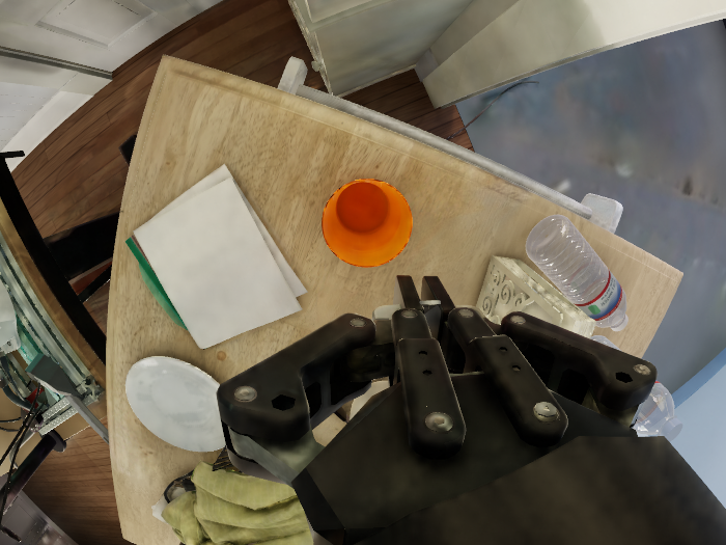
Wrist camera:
Need depth of the point at (123,473) from the camera.
53.3 cm
How much distance separates the camera from the green zip bag at (151,276)?
40.1 cm
Could you tell me how far apart the white patterned napkin holder at (550,307) and the point at (36,217) really are?
193.5 cm
Tell me the distance from the viewpoint to the white patterned napkin holder at (550,307).
28.7 cm
Which is closer to where the photo was taken from, the white folded sheets at (227,238) or the point at (145,381)?
the white folded sheets at (227,238)
